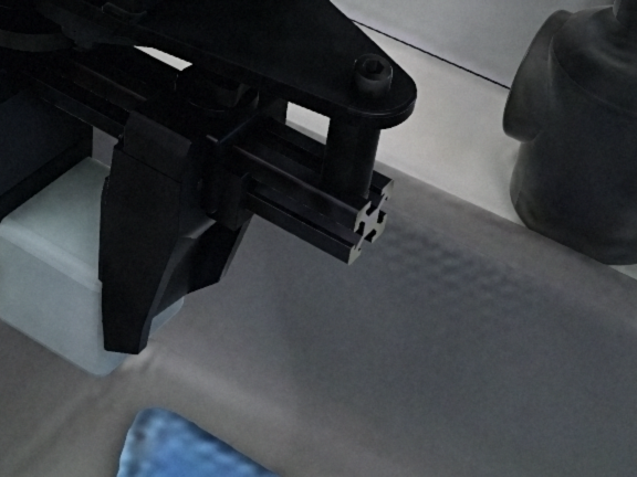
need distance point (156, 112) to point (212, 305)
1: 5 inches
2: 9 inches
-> 1
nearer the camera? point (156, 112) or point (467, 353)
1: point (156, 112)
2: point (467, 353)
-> 1
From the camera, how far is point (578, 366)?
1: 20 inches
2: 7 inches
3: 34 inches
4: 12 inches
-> 4
